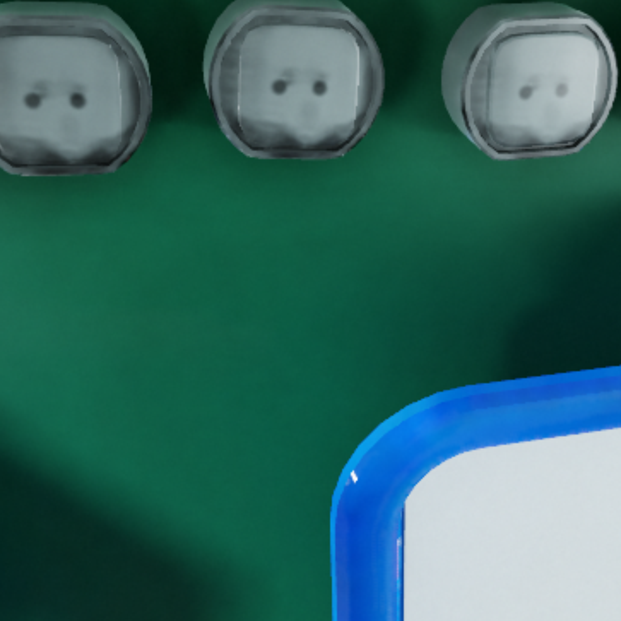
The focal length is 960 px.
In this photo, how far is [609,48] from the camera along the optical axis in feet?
0.514

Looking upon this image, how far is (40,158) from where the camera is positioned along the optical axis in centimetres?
14.9

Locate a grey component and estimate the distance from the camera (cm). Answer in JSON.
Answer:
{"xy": [490, 69], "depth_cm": 15.5}

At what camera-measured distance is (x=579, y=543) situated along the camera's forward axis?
0.187 meters

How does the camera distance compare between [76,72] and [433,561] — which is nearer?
[76,72]

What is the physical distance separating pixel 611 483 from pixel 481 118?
7.5cm

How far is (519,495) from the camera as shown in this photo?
17.8 centimetres

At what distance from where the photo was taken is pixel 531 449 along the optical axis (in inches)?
6.84

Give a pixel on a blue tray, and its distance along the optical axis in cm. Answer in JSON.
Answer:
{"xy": [366, 577], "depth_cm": 15.2}

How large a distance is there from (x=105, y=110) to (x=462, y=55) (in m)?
0.058

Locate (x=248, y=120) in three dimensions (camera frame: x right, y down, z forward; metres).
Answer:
(-0.010, -0.030, 0.151)

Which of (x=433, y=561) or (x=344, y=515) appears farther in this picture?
(x=433, y=561)

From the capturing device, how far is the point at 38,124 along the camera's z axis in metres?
0.146

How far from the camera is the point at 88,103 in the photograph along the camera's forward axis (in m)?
0.146

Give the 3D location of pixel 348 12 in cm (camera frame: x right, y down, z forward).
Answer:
(0.6, -4.6, 14.7)

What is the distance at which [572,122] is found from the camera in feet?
0.527

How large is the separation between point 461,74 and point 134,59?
5.2 centimetres
